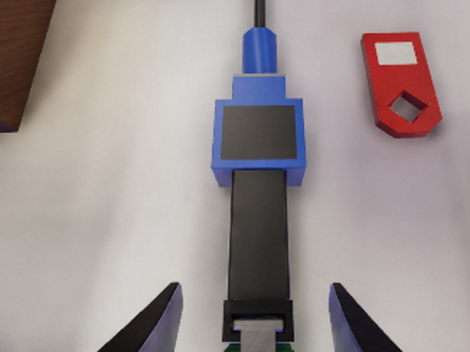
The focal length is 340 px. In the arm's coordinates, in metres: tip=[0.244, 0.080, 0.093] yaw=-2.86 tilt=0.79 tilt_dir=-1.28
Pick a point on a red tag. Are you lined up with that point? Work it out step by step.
Red tag: pixel (407, 75)
Spot straight below the gripper: (258, 303)
Offset right in the image ≈ 0.082 m
Offset up in the image ≈ 0.118 m
Image right, in the arm's axes = (cos(yaw), sin(yaw)) = (cos(-2.86), sin(-2.86)) = (-0.961, -0.278)
Image up, in the arm's axes = (-sin(yaw), cos(yaw)) = (0.278, -0.961)
Move = offset right × image right + offset up × image up = 0.082 × (-0.961, -0.278) + 0.118 × (0.278, -0.961) = (-0.046, -0.136) m
New position = tip + move = (0.244, 0.080) + (-0.046, -0.136) = (0.198, -0.056) m
Distance to move = √((-0.046)² + (-0.136)²) = 0.144 m
Lined up (within 0.02 m)? 0.144 ≥ 0.02, so no
